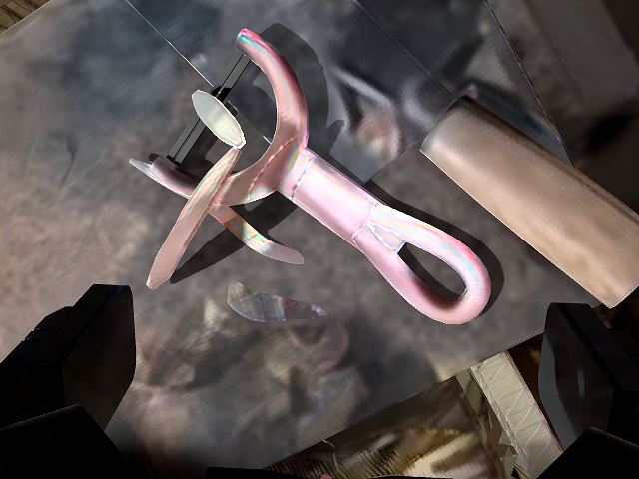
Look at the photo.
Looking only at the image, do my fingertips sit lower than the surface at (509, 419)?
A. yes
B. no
B
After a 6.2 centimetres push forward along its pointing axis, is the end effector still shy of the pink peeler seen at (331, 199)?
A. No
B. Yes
B
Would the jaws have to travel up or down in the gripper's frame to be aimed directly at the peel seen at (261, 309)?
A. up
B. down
B
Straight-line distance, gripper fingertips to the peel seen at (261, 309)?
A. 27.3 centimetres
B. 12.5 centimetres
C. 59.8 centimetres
B
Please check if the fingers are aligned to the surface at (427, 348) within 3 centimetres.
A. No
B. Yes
A
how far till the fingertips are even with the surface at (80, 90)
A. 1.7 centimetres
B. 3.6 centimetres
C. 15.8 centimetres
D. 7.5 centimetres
C
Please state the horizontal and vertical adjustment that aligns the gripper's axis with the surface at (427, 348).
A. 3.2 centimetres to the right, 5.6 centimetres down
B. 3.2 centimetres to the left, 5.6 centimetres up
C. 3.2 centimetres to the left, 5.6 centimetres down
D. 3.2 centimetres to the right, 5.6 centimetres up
A
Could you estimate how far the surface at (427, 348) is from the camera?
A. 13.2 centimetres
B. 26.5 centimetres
B
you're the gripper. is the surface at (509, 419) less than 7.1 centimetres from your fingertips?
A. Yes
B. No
B
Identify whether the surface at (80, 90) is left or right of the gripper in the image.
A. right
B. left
B
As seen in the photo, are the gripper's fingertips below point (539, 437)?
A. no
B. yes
A
